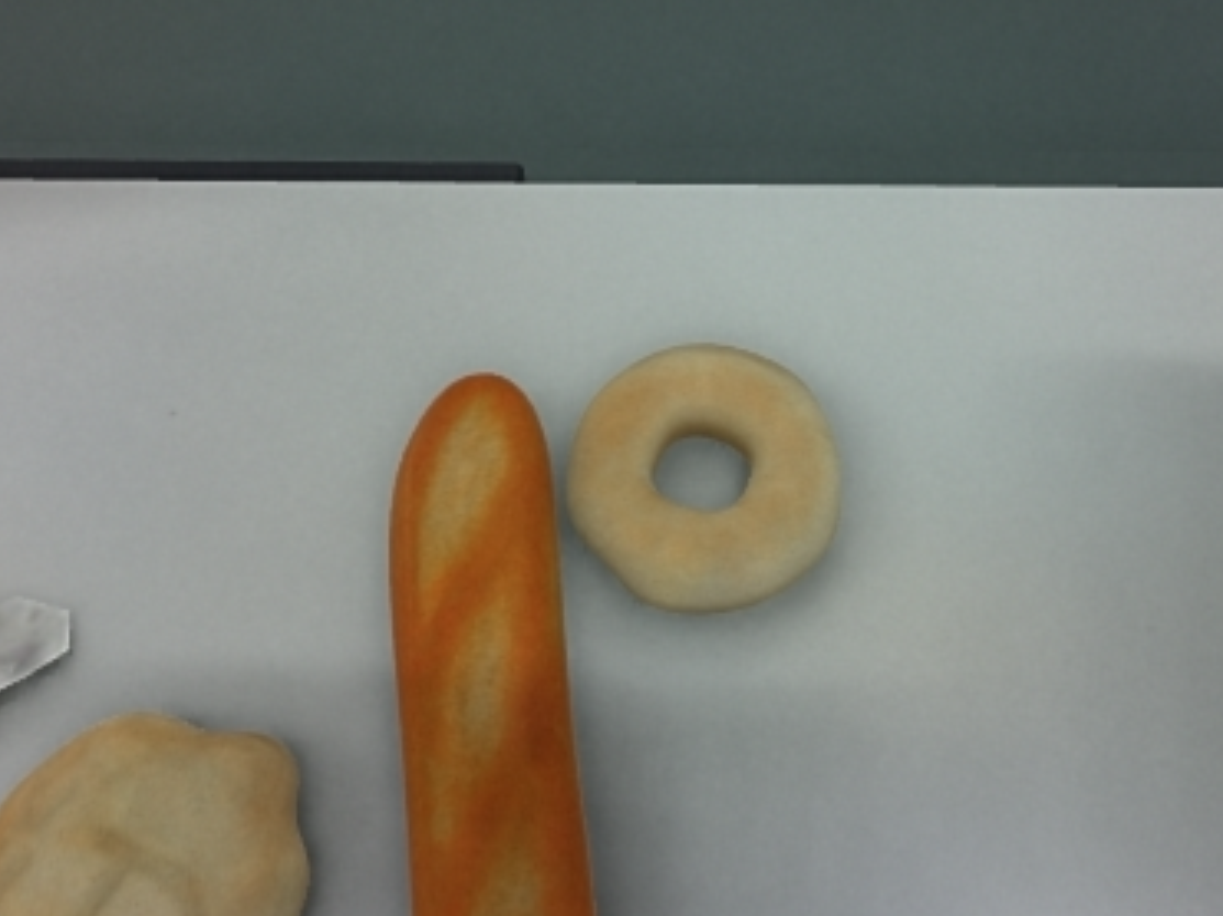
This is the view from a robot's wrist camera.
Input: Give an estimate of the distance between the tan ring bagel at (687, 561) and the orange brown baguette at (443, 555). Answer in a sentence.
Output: A string stretched from the tan ring bagel at (687, 561) to the orange brown baguette at (443, 555) would measure 85 mm.
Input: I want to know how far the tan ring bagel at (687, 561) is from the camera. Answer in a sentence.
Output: The range from the camera to the tan ring bagel at (687, 561) is 382 mm.
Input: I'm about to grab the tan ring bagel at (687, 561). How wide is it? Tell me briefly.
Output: The tan ring bagel at (687, 561) is roughly 102 mm across.
